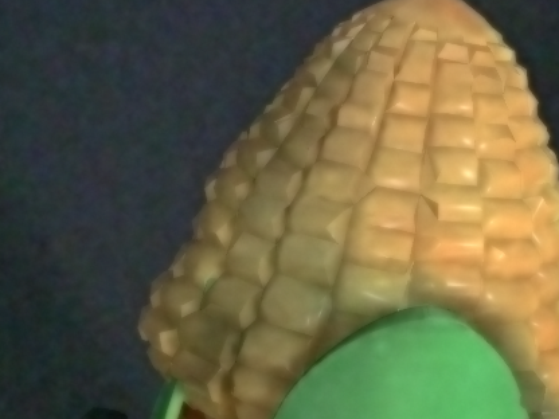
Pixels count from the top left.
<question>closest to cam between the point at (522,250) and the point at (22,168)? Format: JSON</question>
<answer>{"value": "point at (522,250)"}</answer>
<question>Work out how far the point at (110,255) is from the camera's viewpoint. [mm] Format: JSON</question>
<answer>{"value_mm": 244}</answer>
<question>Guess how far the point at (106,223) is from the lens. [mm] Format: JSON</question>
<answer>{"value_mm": 243}</answer>
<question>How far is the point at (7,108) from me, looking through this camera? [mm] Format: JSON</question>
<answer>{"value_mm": 239}</answer>
